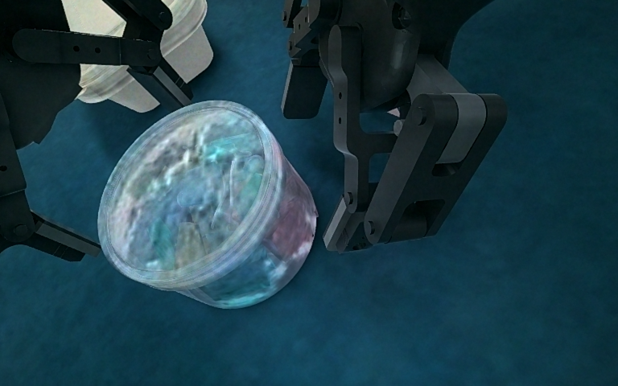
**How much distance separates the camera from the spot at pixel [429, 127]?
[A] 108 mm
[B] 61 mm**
[A]

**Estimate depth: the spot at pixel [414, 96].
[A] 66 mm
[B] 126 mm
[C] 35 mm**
[B]

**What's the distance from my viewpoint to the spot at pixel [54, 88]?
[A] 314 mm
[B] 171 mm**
[B]

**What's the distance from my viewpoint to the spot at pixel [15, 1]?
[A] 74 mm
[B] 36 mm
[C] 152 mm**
[C]

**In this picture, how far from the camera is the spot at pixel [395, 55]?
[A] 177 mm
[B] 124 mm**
[B]

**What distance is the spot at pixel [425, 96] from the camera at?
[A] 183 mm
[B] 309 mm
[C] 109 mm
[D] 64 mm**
[C]

